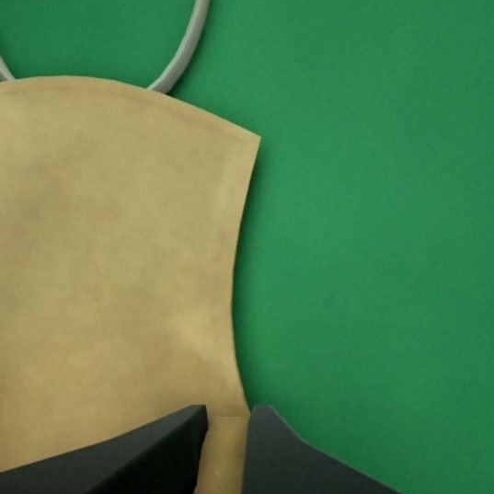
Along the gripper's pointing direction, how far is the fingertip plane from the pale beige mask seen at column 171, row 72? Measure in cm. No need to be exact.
4

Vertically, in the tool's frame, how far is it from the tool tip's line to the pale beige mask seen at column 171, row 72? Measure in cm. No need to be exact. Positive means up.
+6

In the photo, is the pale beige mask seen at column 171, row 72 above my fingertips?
yes

